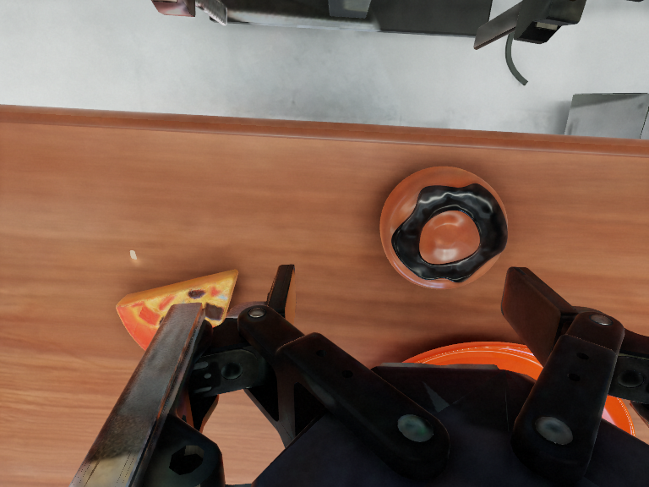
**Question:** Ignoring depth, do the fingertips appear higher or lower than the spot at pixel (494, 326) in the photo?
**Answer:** Higher.

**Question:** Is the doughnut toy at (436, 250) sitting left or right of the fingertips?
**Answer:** Right.

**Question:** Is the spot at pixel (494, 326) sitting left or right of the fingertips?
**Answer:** Right.

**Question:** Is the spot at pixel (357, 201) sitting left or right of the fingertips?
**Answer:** Left.

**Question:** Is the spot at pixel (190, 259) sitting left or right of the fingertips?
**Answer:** Left.

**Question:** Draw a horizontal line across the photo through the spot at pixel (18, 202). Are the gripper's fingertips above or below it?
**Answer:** Below.

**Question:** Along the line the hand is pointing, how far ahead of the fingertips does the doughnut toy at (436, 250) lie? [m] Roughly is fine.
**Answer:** Roughly 0.02 m.

